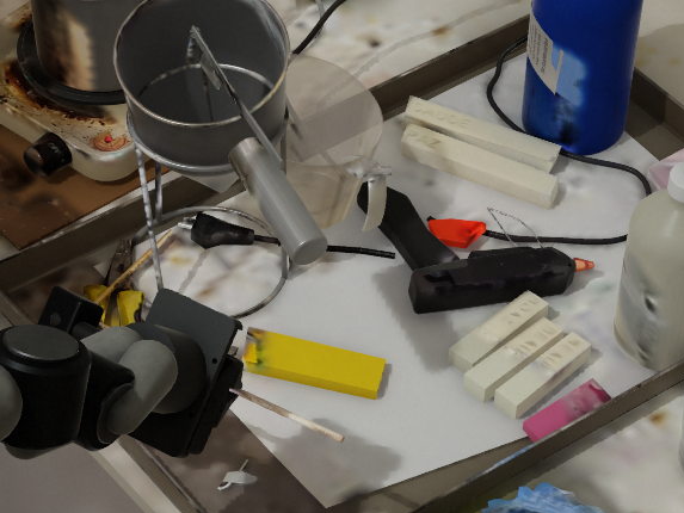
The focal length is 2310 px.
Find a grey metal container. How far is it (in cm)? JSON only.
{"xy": [143, 48], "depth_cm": 177.4}
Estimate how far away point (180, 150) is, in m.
1.732
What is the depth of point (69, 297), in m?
1.590
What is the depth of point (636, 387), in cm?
178.5
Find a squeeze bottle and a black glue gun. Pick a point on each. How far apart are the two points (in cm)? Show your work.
Squeeze bottle: at (669, 288), depth ≈ 176.9 cm
Black glue gun: at (430, 252), depth ≈ 189.4 cm
Gap in the image plane ≈ 18.3 cm
Depth gap = 189.4 - 176.9 = 12.5 cm
Distance = √(gap in the image plane² + depth gap²) = √(18.3² + 12.5²) = 22.2 cm
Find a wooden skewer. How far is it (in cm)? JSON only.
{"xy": [330, 432], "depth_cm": 162.2}
